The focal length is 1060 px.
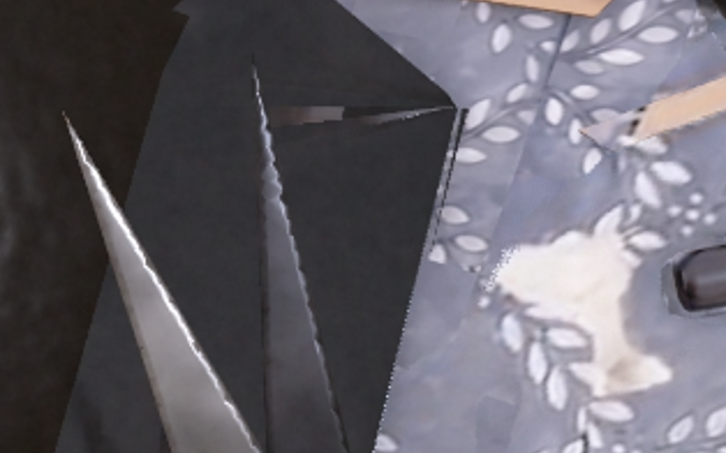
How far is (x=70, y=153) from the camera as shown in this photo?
27.8 centimetres

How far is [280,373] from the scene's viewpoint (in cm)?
15.2

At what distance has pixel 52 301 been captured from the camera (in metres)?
0.266

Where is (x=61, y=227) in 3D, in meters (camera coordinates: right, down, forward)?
(-0.079, 0.000, 0.272)

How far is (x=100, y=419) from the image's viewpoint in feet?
0.868

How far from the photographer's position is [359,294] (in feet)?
1.145

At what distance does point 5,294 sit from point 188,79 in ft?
0.250

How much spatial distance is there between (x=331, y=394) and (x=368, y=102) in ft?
0.690

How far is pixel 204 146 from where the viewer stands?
0.965 feet

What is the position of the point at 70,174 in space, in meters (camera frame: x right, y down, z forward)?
(-0.078, -0.014, 0.277)

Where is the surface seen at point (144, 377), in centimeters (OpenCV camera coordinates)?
(-5.9, 4.0, 27.6)

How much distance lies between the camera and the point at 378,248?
0.357 metres

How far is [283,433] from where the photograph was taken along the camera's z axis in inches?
5.95

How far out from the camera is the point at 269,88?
315 mm

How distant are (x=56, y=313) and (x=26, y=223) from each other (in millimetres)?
27

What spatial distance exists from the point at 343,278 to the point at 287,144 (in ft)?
0.161
